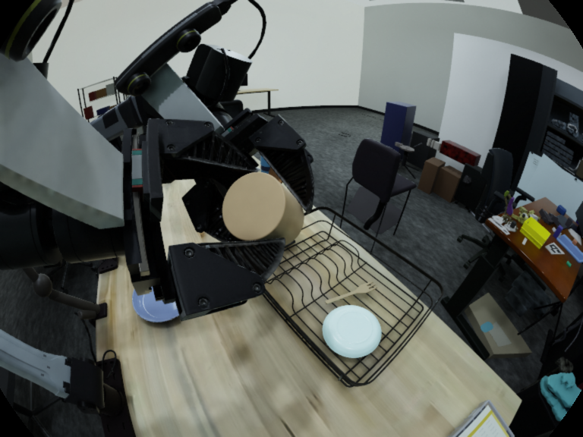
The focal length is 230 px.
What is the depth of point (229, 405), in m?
0.31
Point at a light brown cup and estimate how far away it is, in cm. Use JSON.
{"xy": [265, 202], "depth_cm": 18.1}
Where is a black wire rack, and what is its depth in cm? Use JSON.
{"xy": [385, 246], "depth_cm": 52.4}
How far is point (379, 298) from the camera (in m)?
0.51
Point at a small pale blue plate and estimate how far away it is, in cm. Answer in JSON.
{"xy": [352, 331], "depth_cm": 40.6}
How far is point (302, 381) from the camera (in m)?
0.35
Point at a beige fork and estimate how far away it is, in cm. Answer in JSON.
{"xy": [363, 287], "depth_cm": 50.6}
